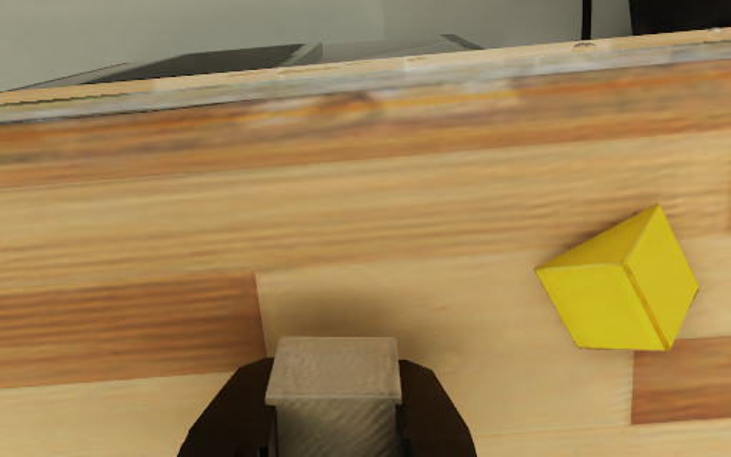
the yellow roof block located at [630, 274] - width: 37 mm.
